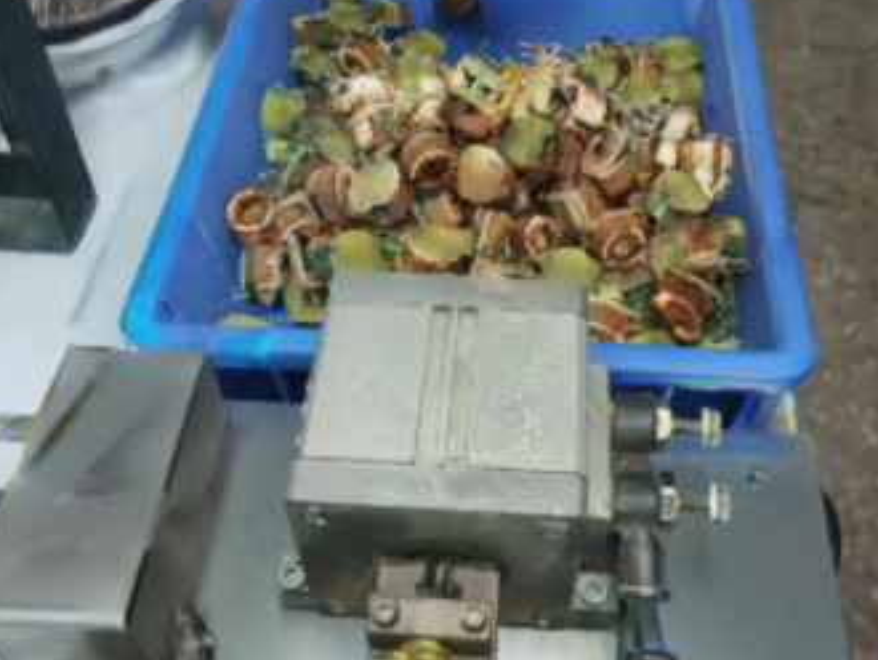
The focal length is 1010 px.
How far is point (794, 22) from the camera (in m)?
1.894
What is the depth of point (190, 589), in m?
0.374
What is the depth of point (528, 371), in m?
0.338
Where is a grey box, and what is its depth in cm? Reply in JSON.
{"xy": [59, 610], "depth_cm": 31.4}
